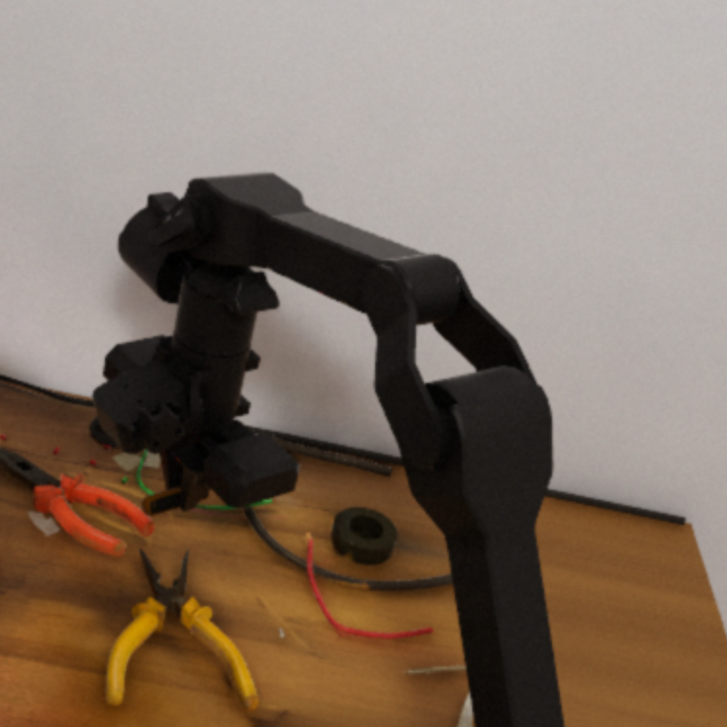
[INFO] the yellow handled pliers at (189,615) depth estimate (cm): 96
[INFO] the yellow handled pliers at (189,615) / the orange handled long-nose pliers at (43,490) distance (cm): 18
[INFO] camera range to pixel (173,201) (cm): 92
